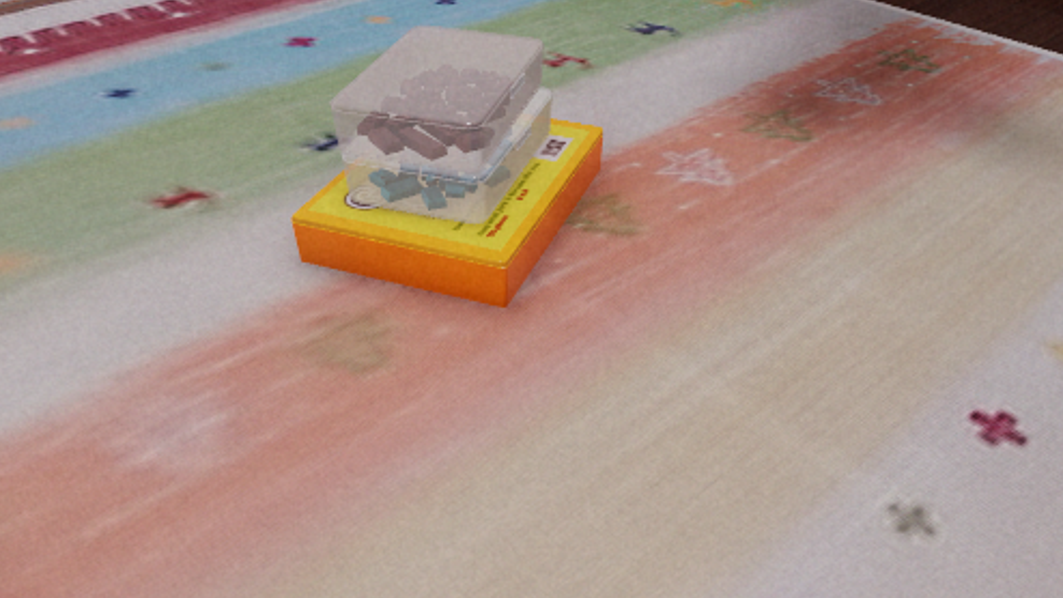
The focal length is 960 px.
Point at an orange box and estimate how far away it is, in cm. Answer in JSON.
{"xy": [319, 229], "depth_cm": 39.8}
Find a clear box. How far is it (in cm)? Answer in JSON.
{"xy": [446, 117], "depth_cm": 37.5}
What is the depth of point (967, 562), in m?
0.29
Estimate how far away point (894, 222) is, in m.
0.45
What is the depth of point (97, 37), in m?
0.61
